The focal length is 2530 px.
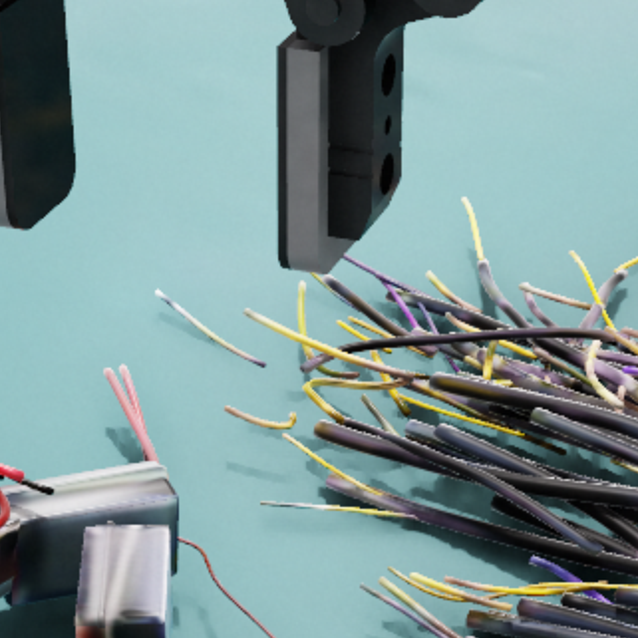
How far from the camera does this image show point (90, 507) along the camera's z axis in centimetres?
63.4

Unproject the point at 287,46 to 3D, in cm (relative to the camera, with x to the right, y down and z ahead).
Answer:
(-0.5, -4.0, 36.8)

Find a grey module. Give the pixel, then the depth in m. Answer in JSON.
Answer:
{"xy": [112, 559], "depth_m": 0.615}

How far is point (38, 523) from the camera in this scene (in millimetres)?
629

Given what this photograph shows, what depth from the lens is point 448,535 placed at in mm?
685

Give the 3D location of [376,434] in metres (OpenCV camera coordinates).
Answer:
(0.016, 0.032, 0.697)

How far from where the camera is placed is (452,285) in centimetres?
83.0

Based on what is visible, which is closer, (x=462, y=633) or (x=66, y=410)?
(x=462, y=633)

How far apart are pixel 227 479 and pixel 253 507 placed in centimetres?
1.7

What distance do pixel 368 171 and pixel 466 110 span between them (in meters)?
0.602

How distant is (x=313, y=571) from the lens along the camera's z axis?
669 mm

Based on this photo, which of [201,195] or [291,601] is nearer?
[291,601]

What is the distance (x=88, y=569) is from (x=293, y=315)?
21.4 cm

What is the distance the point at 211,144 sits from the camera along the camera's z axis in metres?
0.944

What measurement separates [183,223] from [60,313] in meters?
0.080

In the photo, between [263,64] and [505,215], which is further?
[263,64]

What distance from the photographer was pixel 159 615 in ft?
1.942

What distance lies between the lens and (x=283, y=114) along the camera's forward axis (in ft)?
1.223
